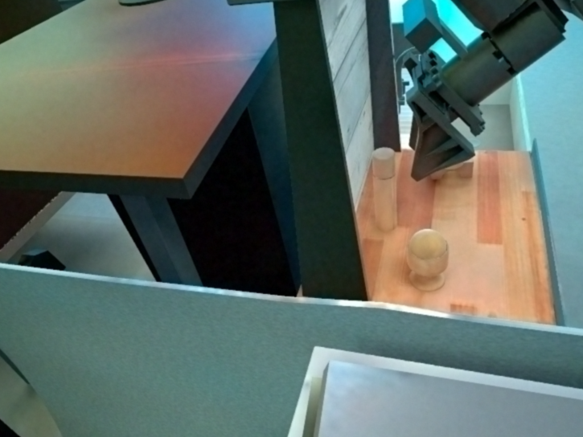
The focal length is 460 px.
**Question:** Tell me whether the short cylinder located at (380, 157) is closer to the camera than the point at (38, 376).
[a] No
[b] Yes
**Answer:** b

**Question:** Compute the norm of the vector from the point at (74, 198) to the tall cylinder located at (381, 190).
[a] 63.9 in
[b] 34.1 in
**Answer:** a

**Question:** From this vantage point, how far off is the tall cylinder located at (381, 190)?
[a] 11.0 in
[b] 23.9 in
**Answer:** b

